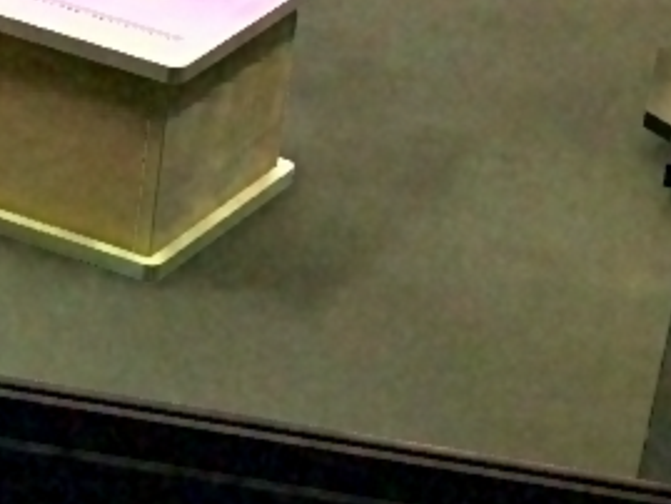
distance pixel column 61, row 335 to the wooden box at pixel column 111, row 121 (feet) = 0.4
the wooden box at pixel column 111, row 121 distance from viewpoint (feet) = 6.6
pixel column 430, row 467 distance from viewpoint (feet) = 6.1
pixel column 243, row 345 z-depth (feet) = 6.5
